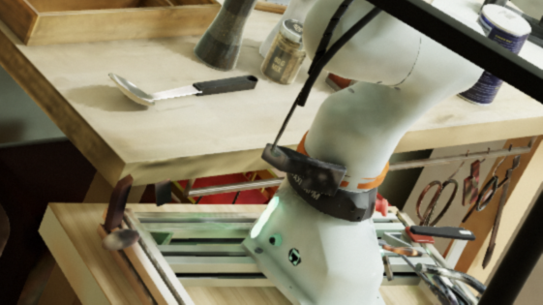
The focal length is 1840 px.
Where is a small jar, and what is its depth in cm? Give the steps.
Location: (279, 55)
Opposite edges: (268, 52), (299, 67)
Size in the image = √((299 - 268)² + (67 - 52)²) = 34 px
Real size ≈ 5.3 cm
Depth = focal length · real size / size in the image = 1840 · 5.3 / 34 = 286.8 cm
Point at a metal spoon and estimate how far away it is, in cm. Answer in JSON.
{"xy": [125, 87], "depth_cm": 253.0}
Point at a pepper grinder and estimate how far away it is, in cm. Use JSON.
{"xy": [211, 49], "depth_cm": 269.7}
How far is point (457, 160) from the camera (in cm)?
301.7
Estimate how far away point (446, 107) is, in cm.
290.6
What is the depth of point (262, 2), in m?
2.934
